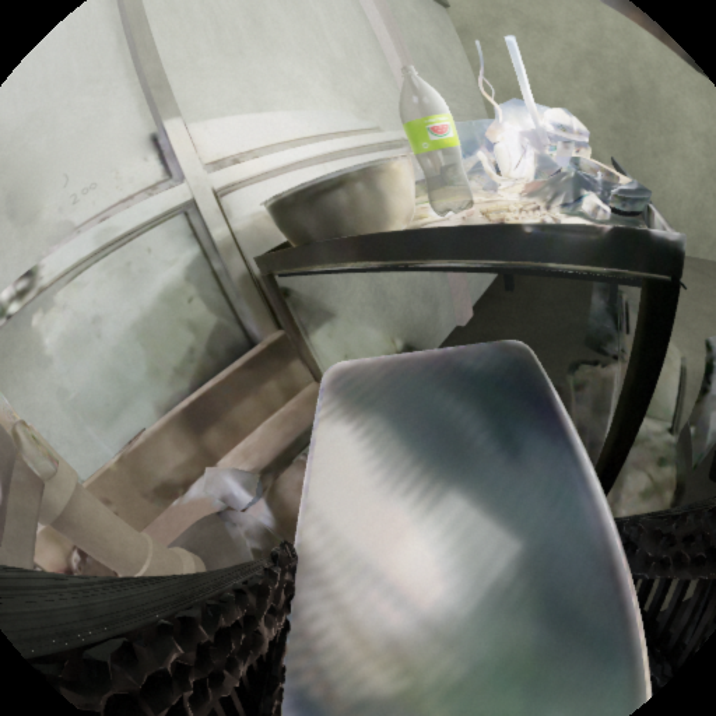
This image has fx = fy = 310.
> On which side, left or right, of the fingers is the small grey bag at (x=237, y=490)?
Left.
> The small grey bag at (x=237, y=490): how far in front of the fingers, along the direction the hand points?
13.7 in.
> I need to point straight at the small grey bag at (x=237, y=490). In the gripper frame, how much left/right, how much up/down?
7.7 in to the left; 4.3 in down.
